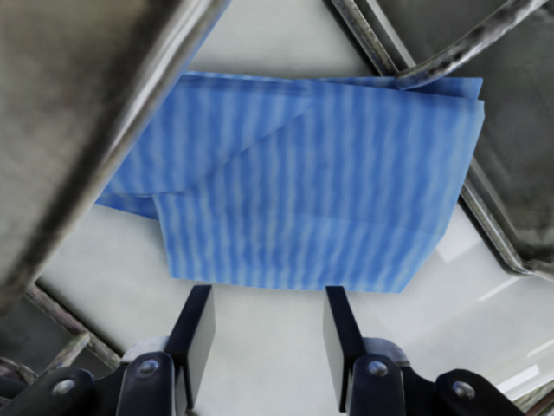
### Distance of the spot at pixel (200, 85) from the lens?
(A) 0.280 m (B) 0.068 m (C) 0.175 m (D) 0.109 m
D

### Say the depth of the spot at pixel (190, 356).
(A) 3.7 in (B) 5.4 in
A

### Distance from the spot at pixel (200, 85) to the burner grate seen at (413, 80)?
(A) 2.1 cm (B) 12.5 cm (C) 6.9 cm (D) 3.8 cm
C

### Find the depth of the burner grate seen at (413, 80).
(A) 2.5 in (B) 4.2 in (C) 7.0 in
B

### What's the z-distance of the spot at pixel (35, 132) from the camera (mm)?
19 mm

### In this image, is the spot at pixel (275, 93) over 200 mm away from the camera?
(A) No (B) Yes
A

